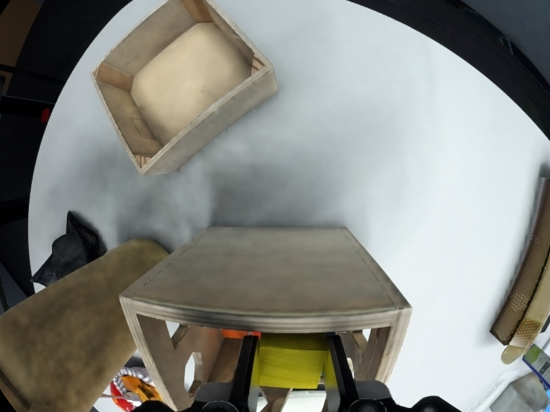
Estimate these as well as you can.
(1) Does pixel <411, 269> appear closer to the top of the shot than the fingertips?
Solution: Yes.
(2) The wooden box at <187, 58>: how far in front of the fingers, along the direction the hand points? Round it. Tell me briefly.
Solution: Looks like 5 inches.
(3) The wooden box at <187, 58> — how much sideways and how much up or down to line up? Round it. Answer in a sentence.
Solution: The move is 4 inches left and 8 inches up.
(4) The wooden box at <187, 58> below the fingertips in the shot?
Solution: No.
